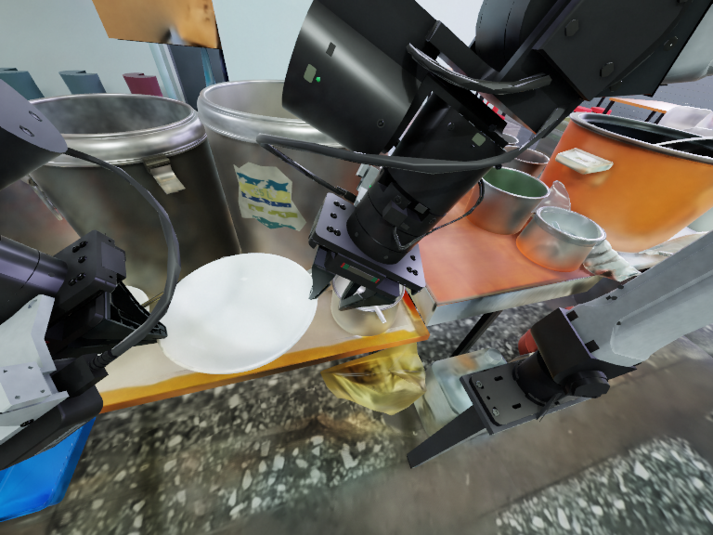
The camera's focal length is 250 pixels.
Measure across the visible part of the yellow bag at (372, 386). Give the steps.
True size ~ 24.9 cm
Edges: (339, 398), (424, 370)
Size in the image = sqrt((424 - 339)**2 + (398 - 370)**2) = 89 px
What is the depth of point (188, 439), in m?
0.884
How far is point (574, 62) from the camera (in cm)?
9.1
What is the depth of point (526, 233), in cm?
61.0
